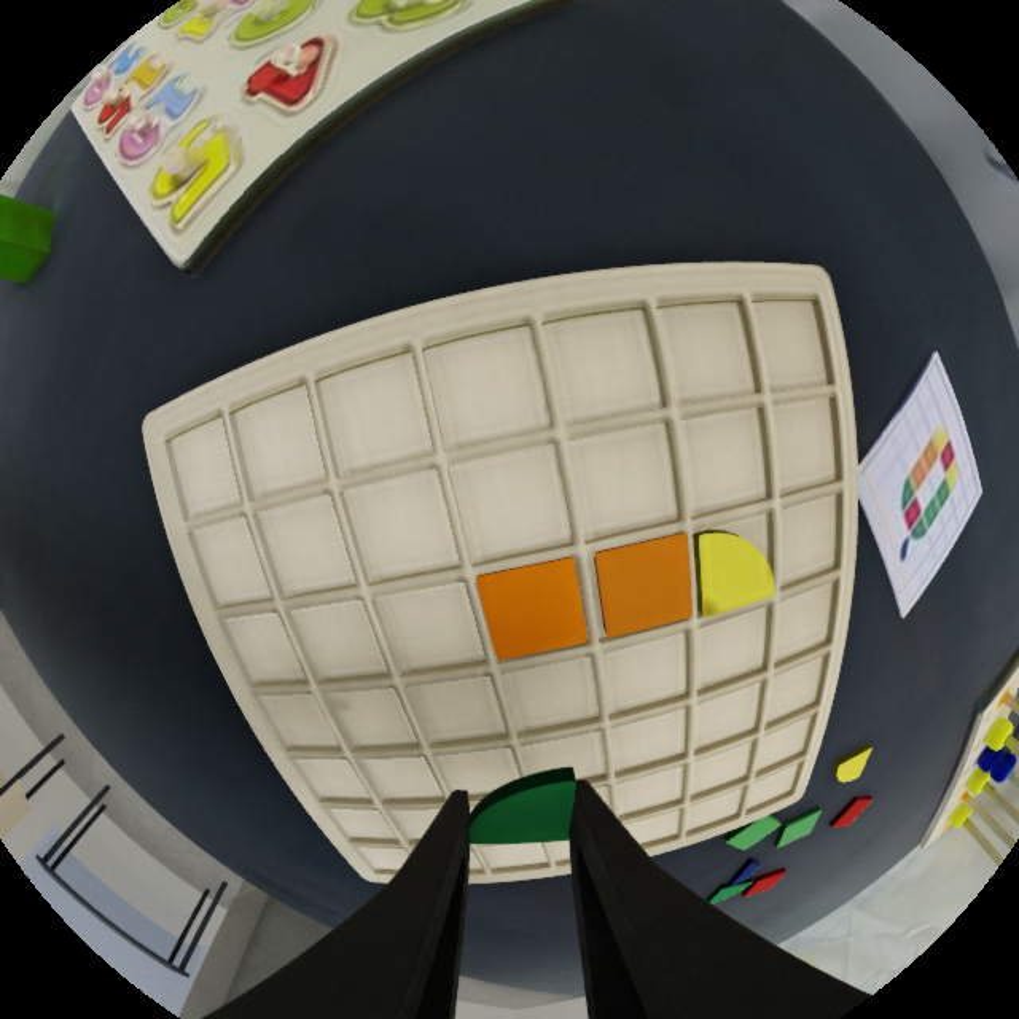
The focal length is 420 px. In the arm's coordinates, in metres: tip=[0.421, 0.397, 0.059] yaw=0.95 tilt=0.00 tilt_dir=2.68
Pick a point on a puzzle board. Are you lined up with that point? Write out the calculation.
Puzzle board: pixel (287, 137)
Going straight down, the gripper lands at: (517, 705)
Error right in the image ≈ -0.069 m
Error up in the image ≈ 0.173 m
Image right, in the arm's axes = (cos(yaw), sin(yaw)) = (cos(0.95), sin(0.95)) = (0.582, 0.813)
Image up, in the arm's axes = (-sin(yaw), cos(yaw)) = (-0.813, 0.582)
Move = error right × image right + error up × image up = -0.069 × (0.582, 0.813) + 0.173 × (-0.813, 0.582) = (-0.181, 0.045) m
Goal = tip + move = (0.421, 0.397) + (-0.181, 0.045) = (0.240, 0.442) m
Distance to move = √((-0.181)² + 0.045²) = 0.187 m
Lined up (within 0.02 m)? 0.187 ≥ 0.02, so no
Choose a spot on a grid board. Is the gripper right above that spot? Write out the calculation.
Grid board: pixel (403, 484)
Going straight down, the gripper lands at: (517, 705)
Error right in the image ≈ -0.028 m
Error up in the image ≈ 0.065 m
Image right, in the arm's axes = (cos(yaw), sin(yaw)) = (cos(0.95), sin(0.95)) = (0.582, 0.813)
Image up, in the arm's axes = (-sin(yaw), cos(yaw)) = (-0.813, 0.582)
Move = error right × image right + error up × image up = -0.028 × (0.582, 0.813) + 0.065 × (-0.813, 0.582) = (-0.069, 0.015) m
Goal = tip + move = (0.421, 0.397) + (-0.069, 0.015) = (0.352, 0.412) m
Distance to move = √((-0.069)² + 0.015²) = 0.071 m
Lined up (within 0.02 m)? 0.071 ≥ 0.02, so no
